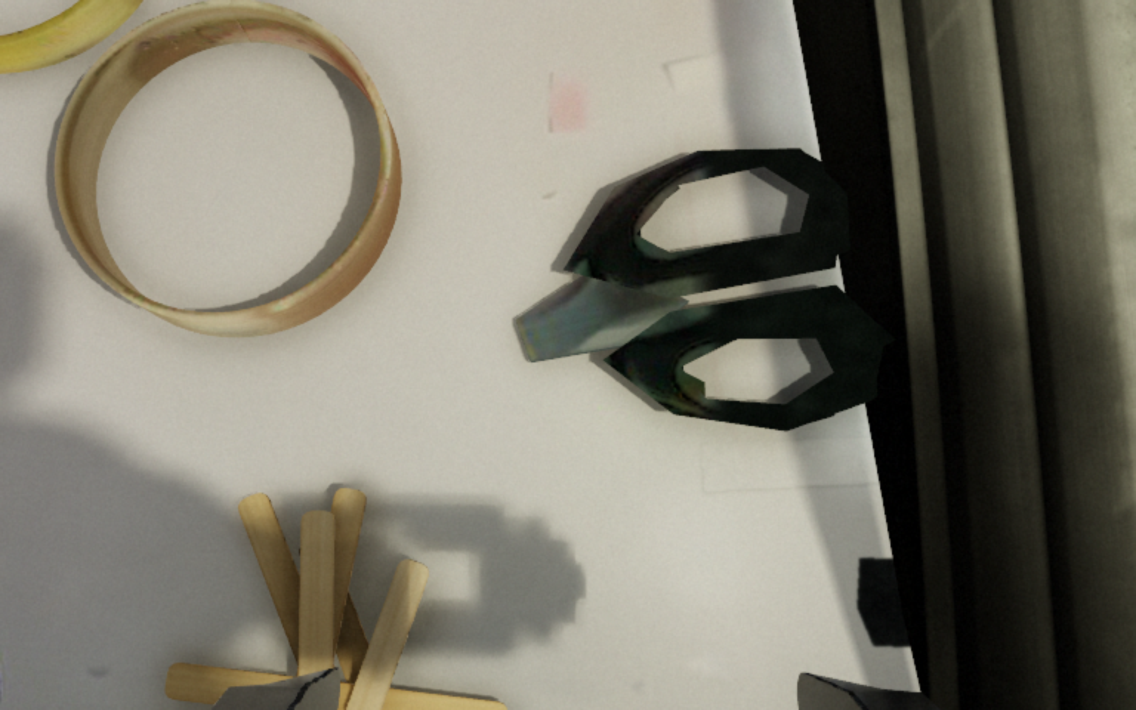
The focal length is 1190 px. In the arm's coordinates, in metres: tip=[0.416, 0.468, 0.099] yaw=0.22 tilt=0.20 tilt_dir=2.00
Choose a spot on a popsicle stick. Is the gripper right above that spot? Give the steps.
Popsicle stick: pixel (261, 508)
Spot straight below the gripper: (569, 647)
Offset right in the picture ≈ -0.084 m
Offset up in the picture ≈ 0.036 m
Picture right, in the arm's axes = (cos(yaw), sin(yaw)) = (cos(0.22), sin(0.22)) = (0.976, 0.218)
Picture up, in the arm's axes = (-sin(yaw), cos(yaw)) = (-0.218, 0.976)
Move = offset right × picture right + offset up × picture up = -0.084 × (0.976, 0.218) + 0.036 × (-0.218, 0.976) = (-0.090, 0.017) m
Target = tip + move = (0.416, 0.468) + (-0.090, 0.017) = (0.326, 0.485) m
Length of the move = √((-0.090)² + 0.017²) = 0.092 m
Lined up (within 0.02 m)? 0.092 ≥ 0.02, so no
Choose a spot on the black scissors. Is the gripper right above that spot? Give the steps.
Black scissors: pixel (636, 323)
Spot straight below the gripper: (569, 647)
Offset right in the picture ≈ 0.018 m
Offset up in the picture ≈ 0.088 m
Picture right, in the arm's axes = (cos(yaw), sin(yaw)) = (cos(0.22), sin(0.22)) = (0.976, 0.218)
Picture up, in the arm's axes = (-sin(yaw), cos(yaw)) = (-0.218, 0.976)
Move = offset right × picture right + offset up × picture up = 0.018 × (0.976, 0.218) + 0.088 × (-0.218, 0.976) = (-0.002, 0.090) m
Target = tip + move = (0.416, 0.468) + (-0.002, 0.090) = (0.414, 0.558) m
Length of the move = √((-0.002)² + 0.090²) = 0.090 m
Lined up (within 0.02 m)? 0.090 ≥ 0.02, so no
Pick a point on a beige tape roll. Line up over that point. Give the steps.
Beige tape roll: pixel (117, 62)
Spot straight below the gripper: (569, 647)
Offset right in the picture ≈ -0.126 m
Offset up in the picture ≈ 0.156 m
Picture right, in the arm's axes = (cos(yaw), sin(yaw)) = (cos(0.22), sin(0.22)) = (0.976, 0.218)
Picture up, in the arm's axes = (-sin(yaw), cos(yaw)) = (-0.218, 0.976)
Move = offset right × picture right + offset up × picture up = -0.126 × (0.976, 0.218) + 0.156 × (-0.218, 0.976) = (-0.157, 0.125) m
Target = tip + move = (0.416, 0.468) + (-0.157, 0.125) = (0.259, 0.593) m
Length of the move = √((-0.157)² + 0.125²) = 0.201 m
Already lined up (within 0.02 m)? 0.201 ≥ 0.02, so no
